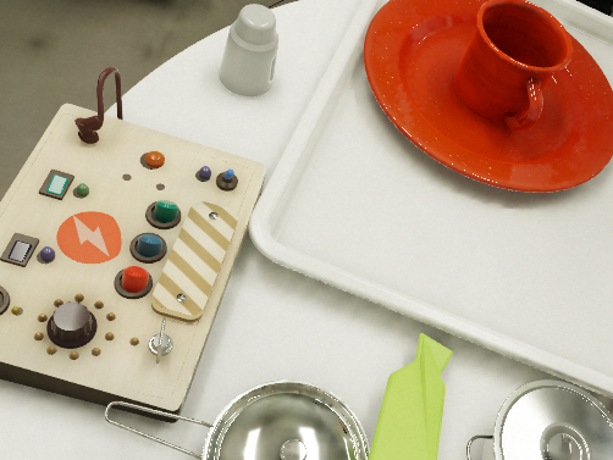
Query: Which is closest to the camera between the point at 584,211 and the point at 375,365?
Result: point at 375,365
Query: Which is closest to the camera between the wooden busy board at pixel 40,298 and the point at 605,358?
Result: wooden busy board at pixel 40,298
Query: Which is closest to the camera between the point at 586,158 and the point at 301,430?
Result: point at 301,430
Query: Which is closest to the camera between the point at 553,230 and the point at 259,245?
Result: point at 259,245
